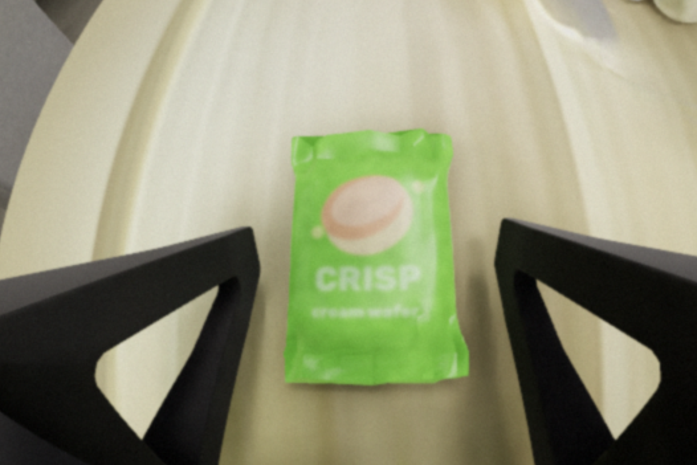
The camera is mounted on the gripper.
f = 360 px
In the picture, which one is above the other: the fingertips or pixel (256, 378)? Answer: the fingertips
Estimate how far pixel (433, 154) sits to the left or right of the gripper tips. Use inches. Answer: 0.7 in right
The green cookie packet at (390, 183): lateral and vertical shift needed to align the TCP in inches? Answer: 0.2 in right; 0.5 in up
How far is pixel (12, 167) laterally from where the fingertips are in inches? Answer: 12.6 in left
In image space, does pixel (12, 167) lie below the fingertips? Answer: no
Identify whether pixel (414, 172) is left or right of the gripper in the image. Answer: right
